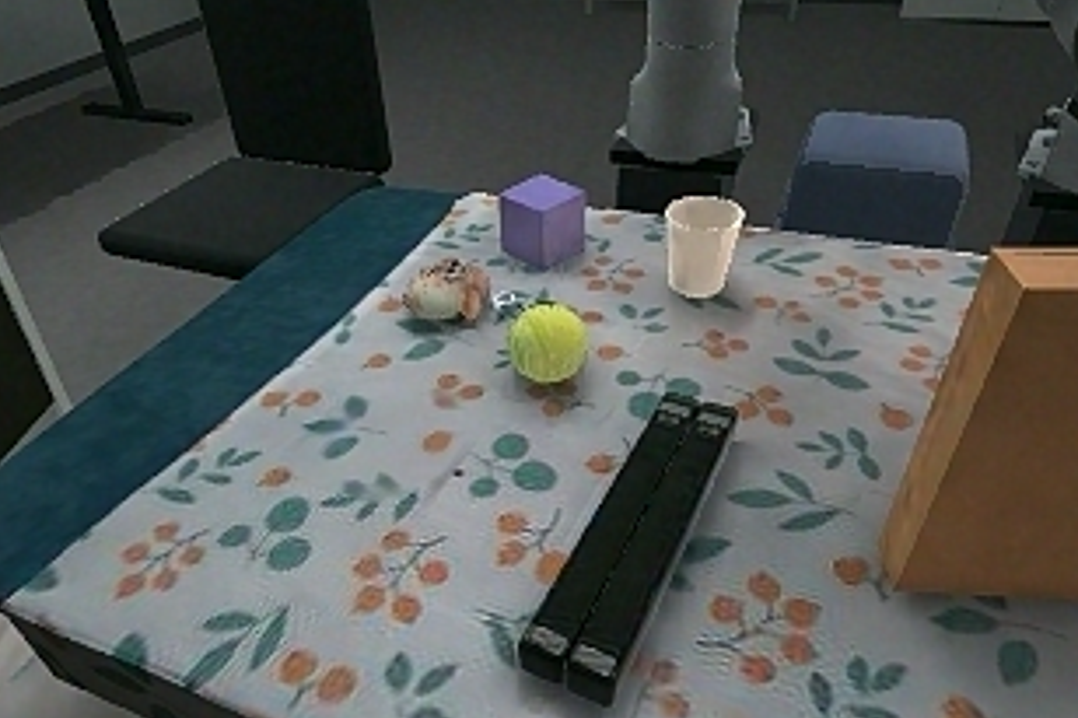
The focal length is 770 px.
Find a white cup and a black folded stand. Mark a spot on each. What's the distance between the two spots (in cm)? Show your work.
White cup: pixel (694, 239), depth: about 72.5 cm
Black folded stand: pixel (628, 537), depth: about 50.5 cm
Difference in the image plane: about 26.3 cm
Depth difference = 72.5 - 50.5 = 22.0 cm
Straight-line distance = sqrt(difference in the image plane^2 + depth difference^2) = sqrt(26.3^2 + 22.0^2) = 34.3 cm
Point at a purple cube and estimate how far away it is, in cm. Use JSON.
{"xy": [533, 208], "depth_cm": 79.8}
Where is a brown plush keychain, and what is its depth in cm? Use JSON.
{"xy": [439, 288], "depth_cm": 74.0}
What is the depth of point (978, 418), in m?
0.398
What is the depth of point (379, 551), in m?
0.541
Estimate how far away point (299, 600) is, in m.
0.512
